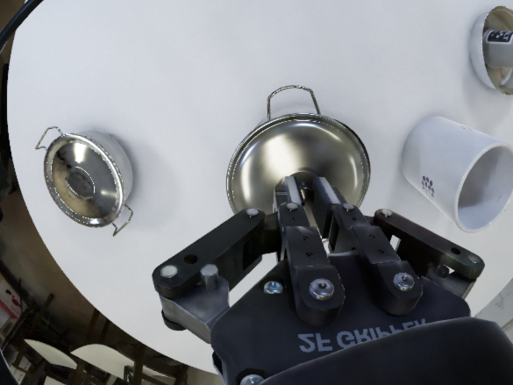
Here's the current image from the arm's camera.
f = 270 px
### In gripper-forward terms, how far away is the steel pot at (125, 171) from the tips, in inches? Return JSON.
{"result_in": 2.9}

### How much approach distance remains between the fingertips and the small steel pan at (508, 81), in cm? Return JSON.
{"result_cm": 8.5}

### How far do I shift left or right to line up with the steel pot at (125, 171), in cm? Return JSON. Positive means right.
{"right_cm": -15.4}

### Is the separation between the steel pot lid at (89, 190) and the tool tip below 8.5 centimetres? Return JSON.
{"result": false}

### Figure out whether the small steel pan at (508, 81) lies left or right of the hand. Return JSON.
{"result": "right"}

